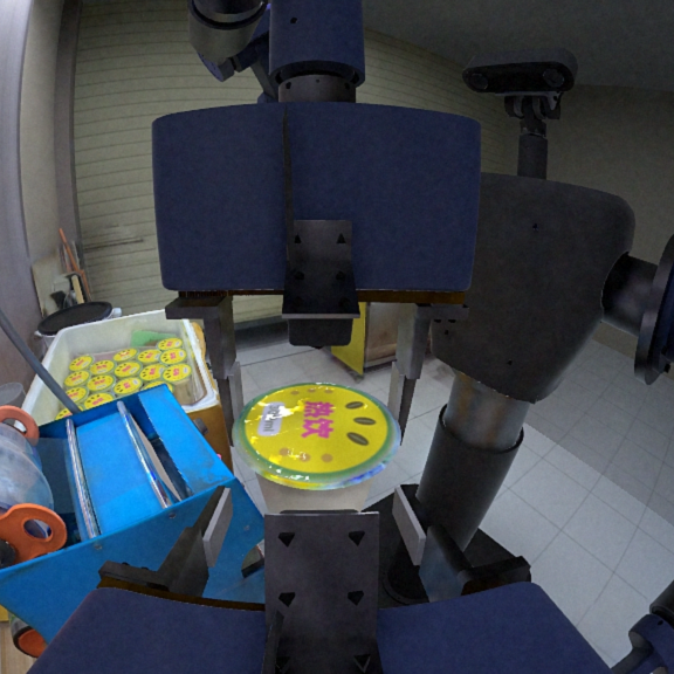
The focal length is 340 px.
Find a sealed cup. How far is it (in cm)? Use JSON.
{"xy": [317, 469], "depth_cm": 15.3}
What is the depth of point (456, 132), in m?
0.122
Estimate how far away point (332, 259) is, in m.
0.141
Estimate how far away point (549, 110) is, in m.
0.289
